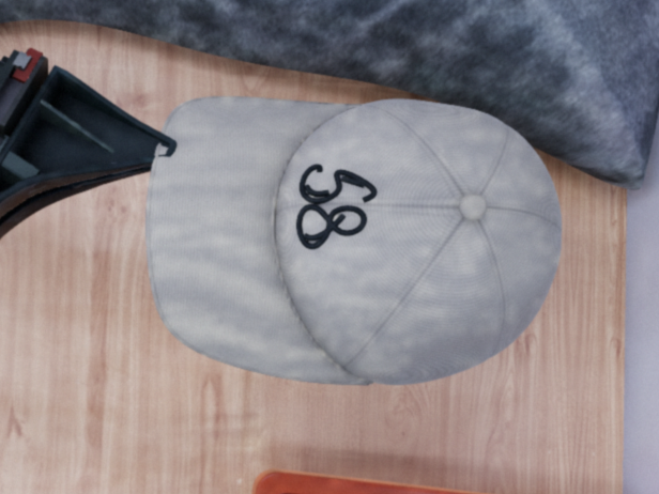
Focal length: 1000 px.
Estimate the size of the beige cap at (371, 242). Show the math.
Real span ~ 25.5 cm
Edges: (145, 238), (561, 246)
Span in the image = sqrt((561 - 145)**2 + (246 - 238)**2) = 416 px
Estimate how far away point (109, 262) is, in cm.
81.7
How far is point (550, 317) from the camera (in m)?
0.841
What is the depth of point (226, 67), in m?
0.838
